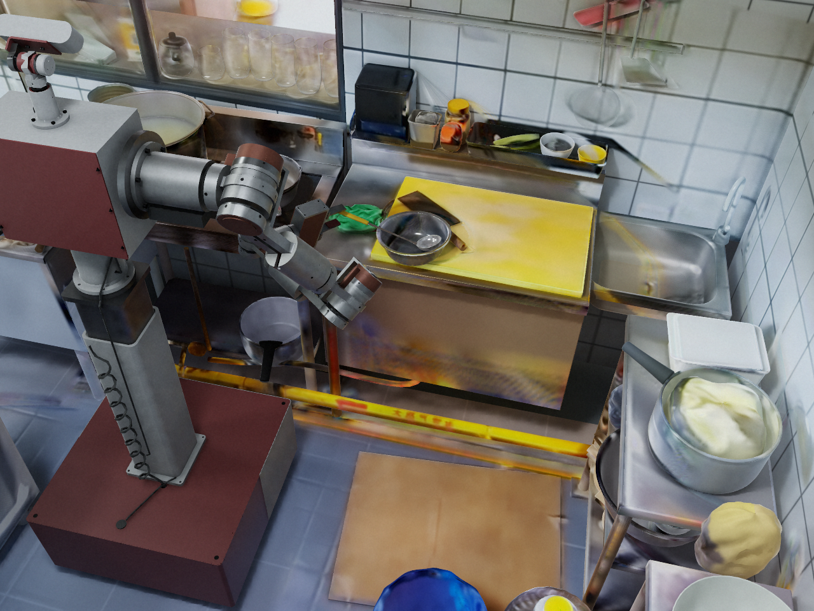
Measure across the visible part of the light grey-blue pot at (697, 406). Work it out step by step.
Actual size ~ 27.7 cm
Edges: (676, 480), (709, 366)
Size in the image = sqrt((709 - 676)**2 + (480 - 366)**2) = 119 px
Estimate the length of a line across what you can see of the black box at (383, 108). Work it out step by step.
Actual size ~ 22.4 cm
Edges: (379, 139), (389, 65)
Size in the image = sqrt((389 - 379)**2 + (139 - 65)**2) = 75 px
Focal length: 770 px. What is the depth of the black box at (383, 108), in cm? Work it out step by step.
Depth = focal length * actual size / size in the image = 770 * 22.4 / 75 = 230.0 cm
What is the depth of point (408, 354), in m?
2.495
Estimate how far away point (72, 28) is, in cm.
138.9
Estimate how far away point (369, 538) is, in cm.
244.9
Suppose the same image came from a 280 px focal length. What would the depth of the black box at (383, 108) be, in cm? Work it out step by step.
Depth = focal length * actual size / size in the image = 280 * 22.4 / 75 = 83.6 cm
